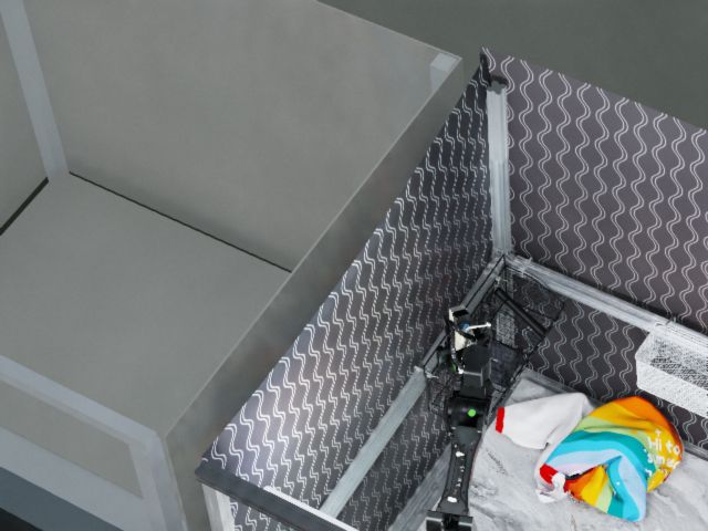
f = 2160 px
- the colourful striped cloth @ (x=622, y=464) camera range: 15.5 feet
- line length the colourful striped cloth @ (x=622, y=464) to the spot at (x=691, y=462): 0.6 feet
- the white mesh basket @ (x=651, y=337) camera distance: 14.8 feet
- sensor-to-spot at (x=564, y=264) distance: 15.2 feet
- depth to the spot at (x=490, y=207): 15.0 feet
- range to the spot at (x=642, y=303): 15.1 feet
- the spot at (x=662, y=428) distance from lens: 15.6 feet
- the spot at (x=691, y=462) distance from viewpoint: 15.7 feet
